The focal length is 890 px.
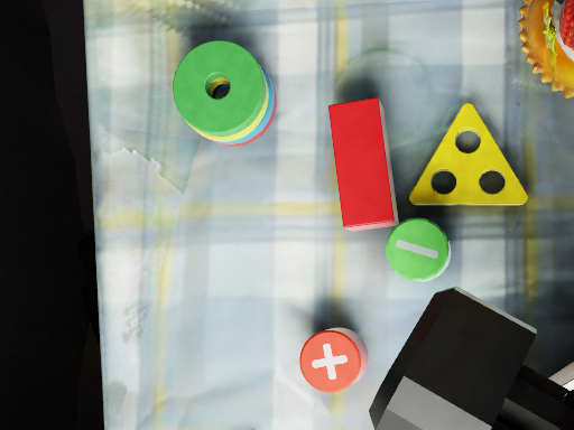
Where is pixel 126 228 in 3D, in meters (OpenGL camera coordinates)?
(-0.083, -0.007, -0.458)

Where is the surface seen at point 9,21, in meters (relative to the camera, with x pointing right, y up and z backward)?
(-0.369, 0.257, -1.184)

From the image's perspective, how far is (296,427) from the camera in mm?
431

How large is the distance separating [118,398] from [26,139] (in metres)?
0.769

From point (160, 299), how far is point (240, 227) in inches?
2.15

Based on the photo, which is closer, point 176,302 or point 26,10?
point 176,302

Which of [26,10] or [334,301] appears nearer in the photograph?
[334,301]

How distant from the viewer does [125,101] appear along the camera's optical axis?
18.25 inches

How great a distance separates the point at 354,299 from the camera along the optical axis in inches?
16.92

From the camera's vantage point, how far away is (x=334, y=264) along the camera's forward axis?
1.423 ft

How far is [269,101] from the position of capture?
0.431 metres

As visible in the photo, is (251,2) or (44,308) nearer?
(251,2)

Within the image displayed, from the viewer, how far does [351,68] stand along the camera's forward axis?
440 mm

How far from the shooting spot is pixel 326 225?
0.436 meters

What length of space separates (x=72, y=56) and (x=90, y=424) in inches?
20.80

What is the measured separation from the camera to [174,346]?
1.466ft

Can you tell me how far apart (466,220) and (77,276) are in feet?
2.870
